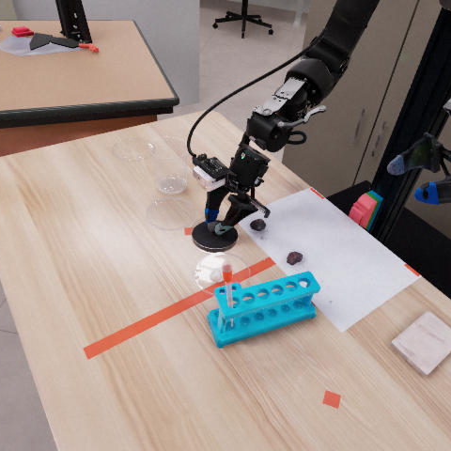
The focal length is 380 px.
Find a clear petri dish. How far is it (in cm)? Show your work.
Position in the image: (174, 221)
Edges: (146, 214), (195, 214)
Apparent size = 195 − 146 = 49 px
Physical size ≈ 9.2 cm
Distance from the camera = focal length × physical size ÷ apparent size = 380 × 9.2 ÷ 49 = 71.3 cm
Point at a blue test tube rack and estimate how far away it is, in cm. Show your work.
Position in the image: (299, 300)
Edges: (207, 321), (319, 285)
Apparent size = √((319 − 207)² + (321 − 285)²) = 118 px
Physical size ≈ 17.2 cm
Distance from the camera = focal length × physical size ÷ apparent size = 380 × 17.2 ÷ 118 = 55.4 cm
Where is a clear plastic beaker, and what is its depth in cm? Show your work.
Position in the image: (175, 162)
Edges: (168, 136), (168, 193)
Apparent size = 193 − 136 = 57 px
Physical size ≈ 11.4 cm
Distance from the camera = focal length × physical size ÷ apparent size = 380 × 11.4 ÷ 57 = 76.0 cm
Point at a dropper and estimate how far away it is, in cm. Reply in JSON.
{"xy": [225, 265], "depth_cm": 43.6}
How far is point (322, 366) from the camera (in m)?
0.532
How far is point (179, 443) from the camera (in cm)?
44.3
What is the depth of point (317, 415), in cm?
48.3
